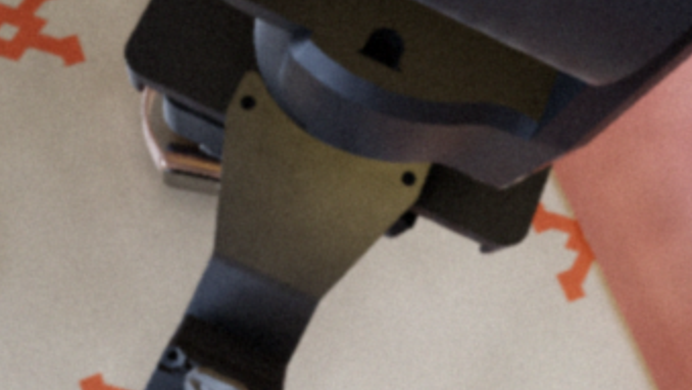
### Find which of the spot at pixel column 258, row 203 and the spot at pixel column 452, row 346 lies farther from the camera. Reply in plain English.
Farther: the spot at pixel column 452, row 346

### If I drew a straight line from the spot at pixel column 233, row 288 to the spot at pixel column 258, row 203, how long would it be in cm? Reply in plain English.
Around 1.9 centimetres.

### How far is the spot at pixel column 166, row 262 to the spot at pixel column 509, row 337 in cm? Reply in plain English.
About 13.1 centimetres apart.

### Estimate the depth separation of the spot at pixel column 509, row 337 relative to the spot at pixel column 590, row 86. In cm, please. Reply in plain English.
Close to 17.6 centimetres.

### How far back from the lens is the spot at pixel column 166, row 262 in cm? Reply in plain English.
I'd estimate 27.0 centimetres.

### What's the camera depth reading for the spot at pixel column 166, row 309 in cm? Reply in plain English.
Around 26.7 centimetres.

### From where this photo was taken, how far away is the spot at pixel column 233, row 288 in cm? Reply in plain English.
I'd estimate 16.1 centimetres.

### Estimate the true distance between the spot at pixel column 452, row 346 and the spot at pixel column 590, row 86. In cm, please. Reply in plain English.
I'd say 18.5 centimetres.

